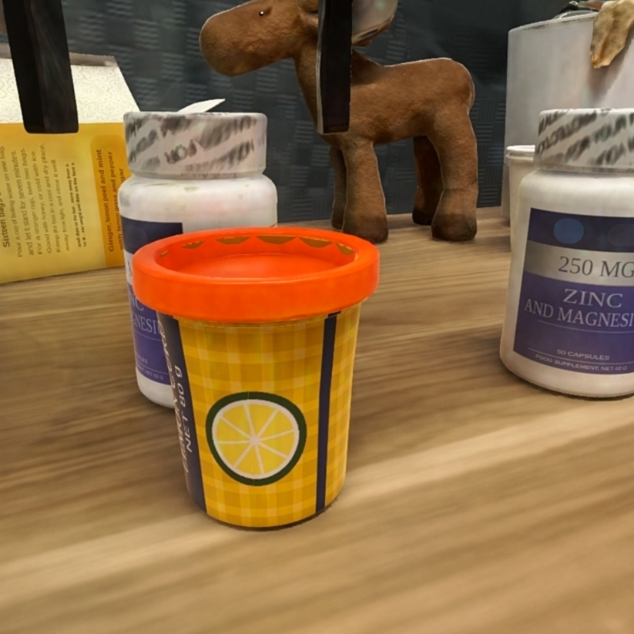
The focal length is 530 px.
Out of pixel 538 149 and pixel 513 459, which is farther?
pixel 538 149

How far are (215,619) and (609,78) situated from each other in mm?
359

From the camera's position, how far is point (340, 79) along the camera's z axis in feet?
0.440

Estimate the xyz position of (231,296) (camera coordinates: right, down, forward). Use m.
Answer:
(-0.014, -0.003, 0.088)

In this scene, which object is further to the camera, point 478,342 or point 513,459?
point 478,342

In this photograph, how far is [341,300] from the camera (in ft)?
0.309

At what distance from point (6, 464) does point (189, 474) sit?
0.052 meters

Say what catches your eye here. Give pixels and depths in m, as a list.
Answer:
- white bottle (567, 243): 0.152 m
- brown plush moose (442, 105): 0.347 m

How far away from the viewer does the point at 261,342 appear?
0.310 feet

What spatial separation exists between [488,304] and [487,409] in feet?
0.326

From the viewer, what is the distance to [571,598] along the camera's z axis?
0.319 ft

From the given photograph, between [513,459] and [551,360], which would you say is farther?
[551,360]

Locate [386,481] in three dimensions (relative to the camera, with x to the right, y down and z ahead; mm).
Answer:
(16, 39, 127)

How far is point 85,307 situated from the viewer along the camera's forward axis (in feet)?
0.798

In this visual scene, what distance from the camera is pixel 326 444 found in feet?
0.363

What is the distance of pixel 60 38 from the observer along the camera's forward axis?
141mm

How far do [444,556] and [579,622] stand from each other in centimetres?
2.4

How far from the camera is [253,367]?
3.81 inches
